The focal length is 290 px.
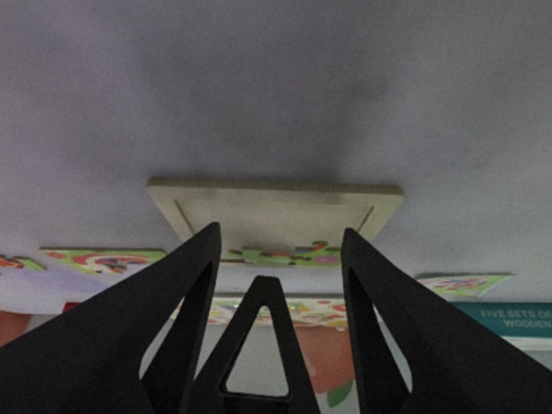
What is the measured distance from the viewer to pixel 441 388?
50mm

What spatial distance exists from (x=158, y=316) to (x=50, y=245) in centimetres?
18.5

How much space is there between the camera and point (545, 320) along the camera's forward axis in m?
0.289

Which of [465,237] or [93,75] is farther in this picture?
[465,237]

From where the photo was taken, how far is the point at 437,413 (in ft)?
0.169

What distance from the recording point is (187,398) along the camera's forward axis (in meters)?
0.095

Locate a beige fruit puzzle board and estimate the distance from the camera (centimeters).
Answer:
(319, 303), 31.0 centimeters

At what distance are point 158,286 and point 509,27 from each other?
0.098 meters

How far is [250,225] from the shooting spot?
0.504 feet

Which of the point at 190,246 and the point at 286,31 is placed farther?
the point at 190,246

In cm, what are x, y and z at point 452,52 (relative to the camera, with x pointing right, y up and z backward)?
(4.3, 3.7, -6.6)

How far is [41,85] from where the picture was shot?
8.2 cm

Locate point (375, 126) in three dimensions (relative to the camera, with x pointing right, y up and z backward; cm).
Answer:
(3.2, 2.6, -9.0)

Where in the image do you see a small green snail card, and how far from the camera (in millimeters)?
(445,286), 251 millimeters

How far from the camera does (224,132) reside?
9.5 cm

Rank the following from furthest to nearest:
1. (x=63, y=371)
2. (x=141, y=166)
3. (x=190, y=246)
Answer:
(x=141, y=166) → (x=190, y=246) → (x=63, y=371)

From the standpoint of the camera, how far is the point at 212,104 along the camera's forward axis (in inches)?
3.33

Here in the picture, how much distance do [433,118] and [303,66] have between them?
4.4cm

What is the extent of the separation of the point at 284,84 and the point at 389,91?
0.029 meters
